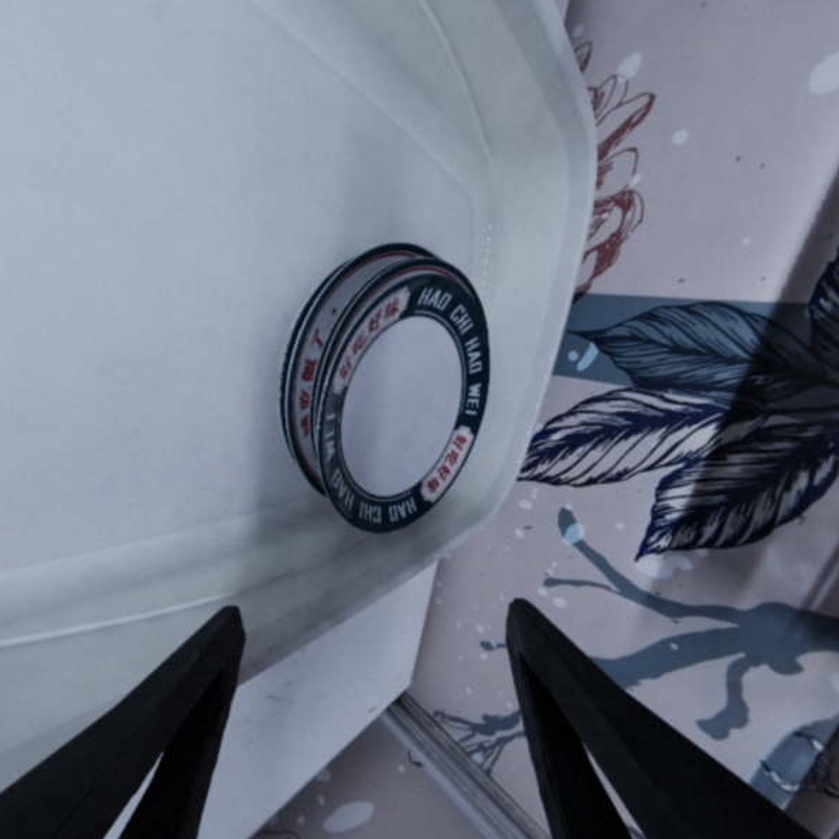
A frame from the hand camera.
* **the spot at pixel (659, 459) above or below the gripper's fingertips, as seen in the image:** Above.
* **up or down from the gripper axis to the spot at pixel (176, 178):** Up.
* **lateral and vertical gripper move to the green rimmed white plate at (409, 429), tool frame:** 2.5 cm to the right, then 1.7 cm down.
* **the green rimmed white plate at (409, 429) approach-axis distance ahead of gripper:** 17.4 cm.
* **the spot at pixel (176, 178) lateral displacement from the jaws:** 8.7 cm to the left.
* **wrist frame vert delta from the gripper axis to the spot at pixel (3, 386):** 4.6 cm up.
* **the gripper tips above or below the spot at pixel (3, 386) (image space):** Below.
